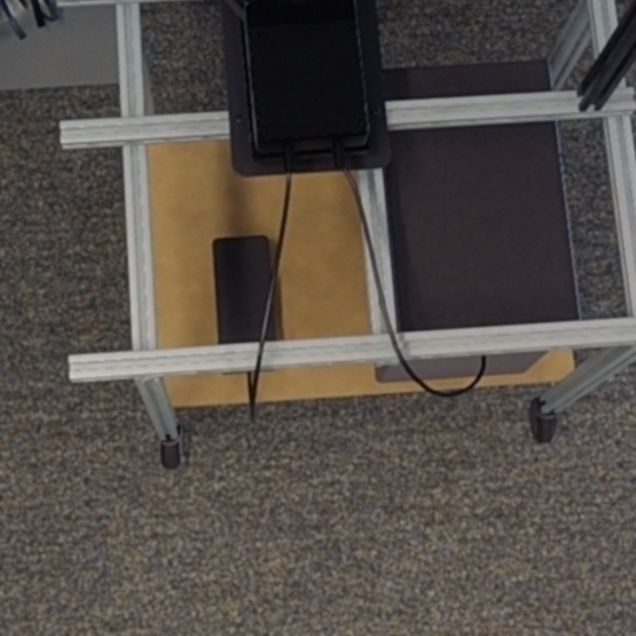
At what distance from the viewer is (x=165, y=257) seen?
1621 mm

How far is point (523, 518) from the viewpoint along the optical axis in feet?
5.765

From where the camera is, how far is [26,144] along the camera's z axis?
181.3cm

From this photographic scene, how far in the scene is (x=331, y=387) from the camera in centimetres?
160.3

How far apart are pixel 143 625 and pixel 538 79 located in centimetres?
74.4

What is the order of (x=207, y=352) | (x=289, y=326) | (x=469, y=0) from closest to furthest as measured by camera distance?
(x=207, y=352), (x=289, y=326), (x=469, y=0)

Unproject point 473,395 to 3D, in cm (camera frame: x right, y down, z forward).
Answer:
(17.7, 8.8, 178.1)

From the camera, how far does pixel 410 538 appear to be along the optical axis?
1.747 meters

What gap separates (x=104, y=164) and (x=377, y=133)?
60.2cm

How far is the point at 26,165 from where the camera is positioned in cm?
180.8

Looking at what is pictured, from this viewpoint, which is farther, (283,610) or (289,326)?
(283,610)

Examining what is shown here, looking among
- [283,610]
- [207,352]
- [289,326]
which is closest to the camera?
[207,352]

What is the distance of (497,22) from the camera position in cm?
187.2

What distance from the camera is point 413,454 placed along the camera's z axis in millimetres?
1765

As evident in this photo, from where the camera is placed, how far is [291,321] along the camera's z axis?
63.56 inches

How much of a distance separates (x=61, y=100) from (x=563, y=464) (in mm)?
720

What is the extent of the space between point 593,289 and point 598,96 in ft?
1.807

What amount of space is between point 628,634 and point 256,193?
0.636 metres

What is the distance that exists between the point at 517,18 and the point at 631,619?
0.714 meters

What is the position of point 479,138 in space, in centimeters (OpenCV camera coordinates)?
(14.4, -16.0, 138.2)

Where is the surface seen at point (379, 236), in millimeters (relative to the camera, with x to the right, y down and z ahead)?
(52, -68, 1302)

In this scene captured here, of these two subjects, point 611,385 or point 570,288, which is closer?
point 570,288

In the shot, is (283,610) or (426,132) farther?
(283,610)
